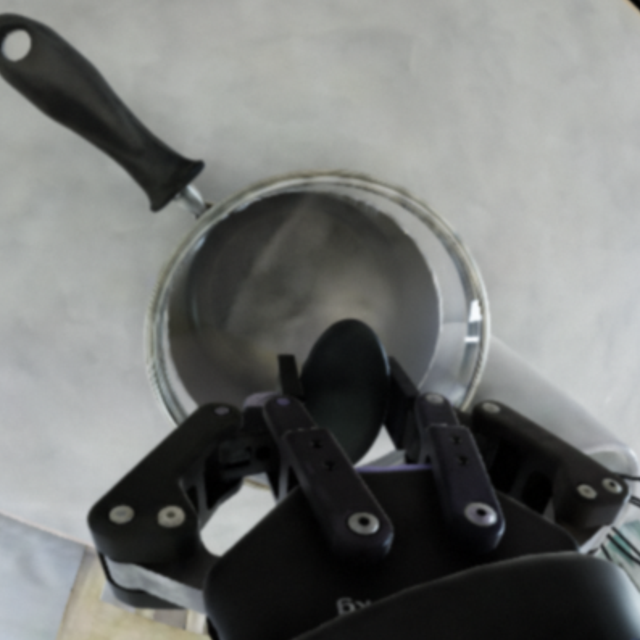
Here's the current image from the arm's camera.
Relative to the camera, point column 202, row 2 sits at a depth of 23.6 centimeters.
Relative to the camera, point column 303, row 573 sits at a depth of 6.6 centimeters.
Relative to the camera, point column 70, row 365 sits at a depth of 30.2 centimeters.
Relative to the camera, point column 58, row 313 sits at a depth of 28.8 centimeters.
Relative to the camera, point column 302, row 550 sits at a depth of 7.2 centimeters.
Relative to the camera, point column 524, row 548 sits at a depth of 7.3 centimeters.
